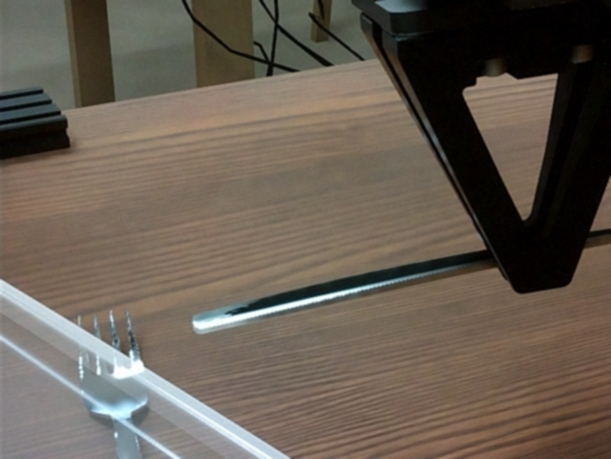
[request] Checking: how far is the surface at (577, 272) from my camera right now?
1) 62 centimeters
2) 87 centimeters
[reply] 1)
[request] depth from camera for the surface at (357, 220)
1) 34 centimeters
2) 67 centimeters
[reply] 2)
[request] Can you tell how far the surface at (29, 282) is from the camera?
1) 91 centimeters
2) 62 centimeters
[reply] 2)
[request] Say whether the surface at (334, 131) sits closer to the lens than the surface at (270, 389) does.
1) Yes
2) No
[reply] 2)
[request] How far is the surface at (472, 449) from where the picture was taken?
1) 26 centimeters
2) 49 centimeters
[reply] 2)
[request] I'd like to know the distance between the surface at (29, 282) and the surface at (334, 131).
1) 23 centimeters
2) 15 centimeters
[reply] 1)
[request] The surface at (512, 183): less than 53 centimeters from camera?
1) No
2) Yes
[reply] 1)
